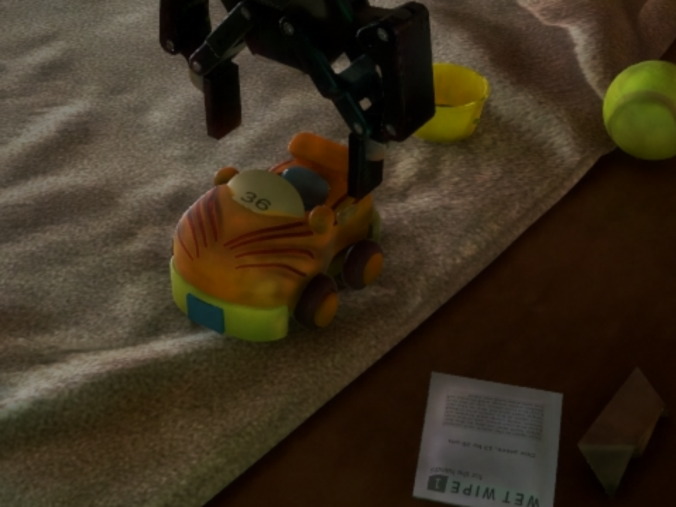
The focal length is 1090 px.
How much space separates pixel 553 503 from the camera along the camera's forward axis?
491mm

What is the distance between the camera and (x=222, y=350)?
548 millimetres

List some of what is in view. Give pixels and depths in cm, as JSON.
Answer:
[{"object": "small white printed packet", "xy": [481, 441], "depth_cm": 51.4}, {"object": "yellow tennis ball", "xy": [642, 113], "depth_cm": 66.8}]

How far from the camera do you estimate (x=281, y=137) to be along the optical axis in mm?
709

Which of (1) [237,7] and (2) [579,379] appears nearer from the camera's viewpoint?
(1) [237,7]

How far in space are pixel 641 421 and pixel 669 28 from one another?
0.427 m

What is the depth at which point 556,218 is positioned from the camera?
2.159ft

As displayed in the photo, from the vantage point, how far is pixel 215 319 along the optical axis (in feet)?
1.807

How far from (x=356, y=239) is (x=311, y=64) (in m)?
0.126

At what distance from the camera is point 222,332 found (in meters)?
0.553

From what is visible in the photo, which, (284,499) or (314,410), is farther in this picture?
(314,410)

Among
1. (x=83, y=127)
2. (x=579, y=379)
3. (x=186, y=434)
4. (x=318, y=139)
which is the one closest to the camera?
(x=186, y=434)

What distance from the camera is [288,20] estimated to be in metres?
0.496

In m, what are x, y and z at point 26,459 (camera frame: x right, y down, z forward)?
(-0.140, 0.092, 0.496)

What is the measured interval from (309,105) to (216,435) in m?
0.299

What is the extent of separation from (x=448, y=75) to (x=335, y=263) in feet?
0.678

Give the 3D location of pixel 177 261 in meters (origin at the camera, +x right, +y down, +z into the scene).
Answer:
(-0.083, 0.004, 0.561)

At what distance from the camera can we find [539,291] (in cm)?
60.5
